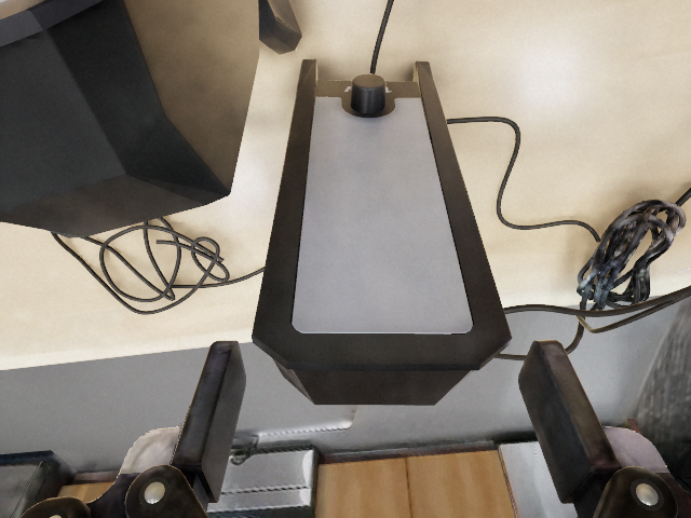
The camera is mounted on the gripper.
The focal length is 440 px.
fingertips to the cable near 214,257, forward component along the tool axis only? 120 mm.
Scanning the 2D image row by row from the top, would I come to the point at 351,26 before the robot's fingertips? Yes.
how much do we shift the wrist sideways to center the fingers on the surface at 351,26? Left 8 mm.
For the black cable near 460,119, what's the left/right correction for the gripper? Right 51 mm.
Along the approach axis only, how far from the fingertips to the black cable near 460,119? 134 mm.
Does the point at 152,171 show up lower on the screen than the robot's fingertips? No.
